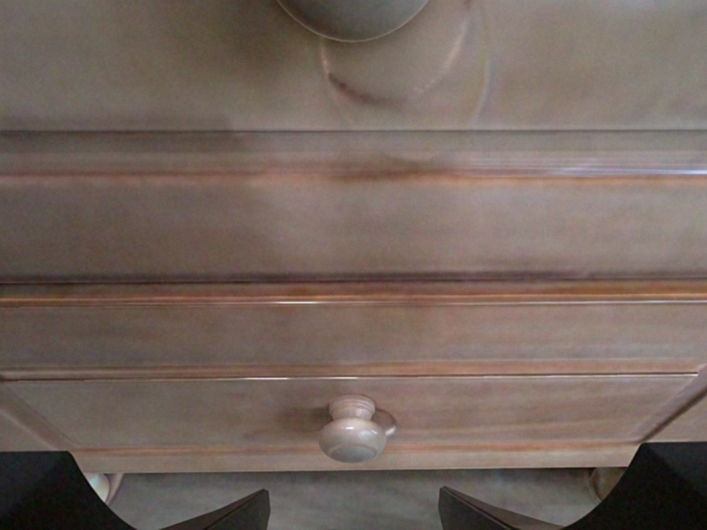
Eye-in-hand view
To reach pixel (133,354), the hand has to go left.
On the wrist cam picture, pixel (679,379) is away from where the fingers aim, vertically, by 38 millimetres up.
You point straight at pixel (683,395) after moving 149 millimetres right and 24 millimetres up.
The fingertips would draw even with pixel (679,379) after a forward move of 21 millimetres.
